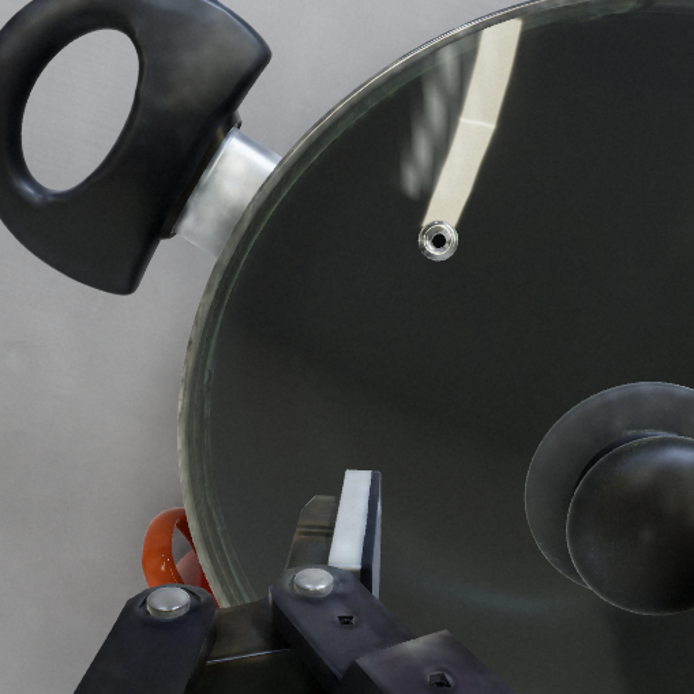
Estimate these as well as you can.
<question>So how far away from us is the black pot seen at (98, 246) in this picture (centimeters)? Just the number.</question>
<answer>23.0</answer>
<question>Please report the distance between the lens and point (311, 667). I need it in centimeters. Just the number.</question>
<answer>10.4</answer>
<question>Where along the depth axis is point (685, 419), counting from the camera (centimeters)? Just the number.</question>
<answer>20.7</answer>
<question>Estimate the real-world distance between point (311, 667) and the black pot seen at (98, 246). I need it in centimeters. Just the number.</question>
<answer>15.4</answer>
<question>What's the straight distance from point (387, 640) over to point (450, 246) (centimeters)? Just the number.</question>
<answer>12.3</answer>
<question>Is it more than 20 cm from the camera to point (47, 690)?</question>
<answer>Yes.</answer>
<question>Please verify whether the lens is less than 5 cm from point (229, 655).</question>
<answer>No.</answer>
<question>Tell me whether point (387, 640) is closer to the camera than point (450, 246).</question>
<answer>Yes.</answer>
